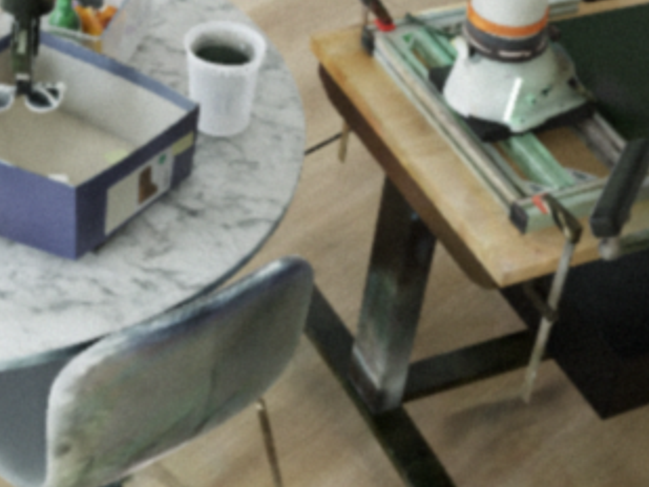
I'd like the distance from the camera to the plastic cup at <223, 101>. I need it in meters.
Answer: 2.1
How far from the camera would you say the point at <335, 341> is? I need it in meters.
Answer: 2.8
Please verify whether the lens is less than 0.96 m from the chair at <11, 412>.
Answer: No.
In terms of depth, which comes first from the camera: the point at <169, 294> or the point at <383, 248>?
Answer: point at <169, 294>
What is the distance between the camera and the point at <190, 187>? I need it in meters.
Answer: 2.1
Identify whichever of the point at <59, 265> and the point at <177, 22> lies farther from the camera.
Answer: point at <177, 22>
